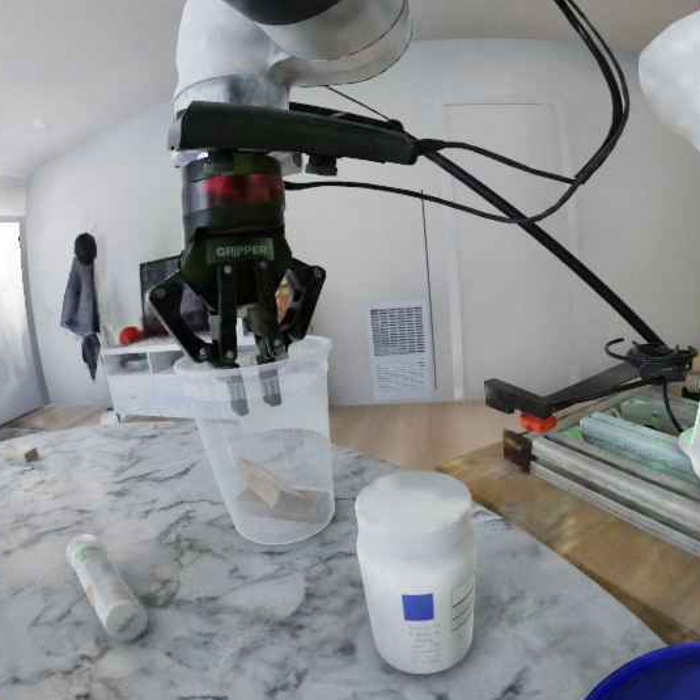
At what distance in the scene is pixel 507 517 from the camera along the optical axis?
0.991 ft

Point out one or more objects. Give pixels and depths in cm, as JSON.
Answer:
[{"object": "white pill bottle", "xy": [420, 630], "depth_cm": 13.5}, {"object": "small white tube", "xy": [121, 624], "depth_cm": 16.5}, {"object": "large translucent tub", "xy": [266, 410], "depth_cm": 23.7}]

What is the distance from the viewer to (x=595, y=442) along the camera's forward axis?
367 millimetres

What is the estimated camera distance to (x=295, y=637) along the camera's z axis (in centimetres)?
17.9

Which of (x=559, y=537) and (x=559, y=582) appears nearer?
(x=559, y=582)

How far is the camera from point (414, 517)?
0.136 metres

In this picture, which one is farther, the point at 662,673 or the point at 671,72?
the point at 671,72

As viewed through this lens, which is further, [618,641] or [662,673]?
[618,641]

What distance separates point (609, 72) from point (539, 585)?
1.298ft

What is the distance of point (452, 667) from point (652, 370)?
0.408 metres

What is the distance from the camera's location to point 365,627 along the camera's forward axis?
182 millimetres

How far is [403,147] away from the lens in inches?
8.58

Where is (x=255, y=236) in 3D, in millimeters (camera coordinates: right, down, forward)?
(-66, -78, 263)

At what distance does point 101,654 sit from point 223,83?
35.5 centimetres

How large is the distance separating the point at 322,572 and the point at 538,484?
0.742 feet

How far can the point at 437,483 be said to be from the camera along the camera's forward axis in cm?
15.8

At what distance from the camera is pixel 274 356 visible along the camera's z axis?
0.279 m

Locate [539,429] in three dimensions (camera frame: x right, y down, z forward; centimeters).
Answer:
(19.0, 8.1, 36.1)
